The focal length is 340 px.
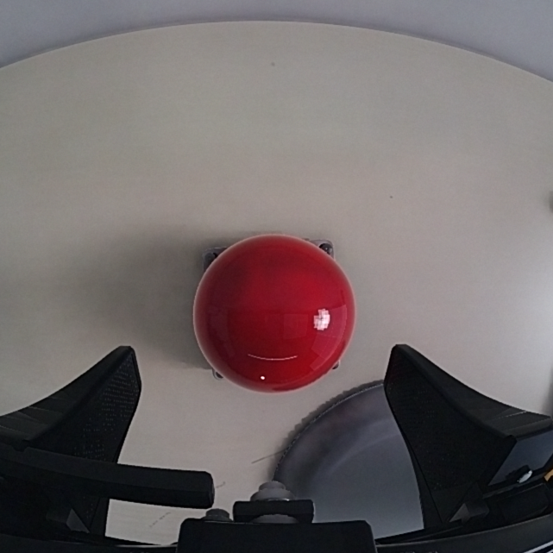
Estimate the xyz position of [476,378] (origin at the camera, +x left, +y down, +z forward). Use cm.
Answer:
(-16.4, 8.1, 24.0)

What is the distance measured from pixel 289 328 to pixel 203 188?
125 mm

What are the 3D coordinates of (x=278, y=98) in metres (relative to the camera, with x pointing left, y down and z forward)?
(-0.003, -0.130, 0.229)

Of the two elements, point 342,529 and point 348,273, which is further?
point 348,273

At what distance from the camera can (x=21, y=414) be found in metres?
0.066

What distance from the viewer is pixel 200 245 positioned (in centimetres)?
22.9

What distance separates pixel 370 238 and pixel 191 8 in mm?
225

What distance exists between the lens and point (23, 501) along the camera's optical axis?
2.13 inches

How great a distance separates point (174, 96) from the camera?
226 millimetres

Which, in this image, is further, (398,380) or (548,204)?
(548,204)

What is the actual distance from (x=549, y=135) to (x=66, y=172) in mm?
429

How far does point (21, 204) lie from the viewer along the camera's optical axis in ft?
0.729

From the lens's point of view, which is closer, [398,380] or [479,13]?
[398,380]

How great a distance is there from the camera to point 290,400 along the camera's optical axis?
234 mm

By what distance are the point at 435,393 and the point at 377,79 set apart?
0.776 ft

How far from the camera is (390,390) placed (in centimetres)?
12.5

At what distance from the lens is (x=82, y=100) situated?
0.223m
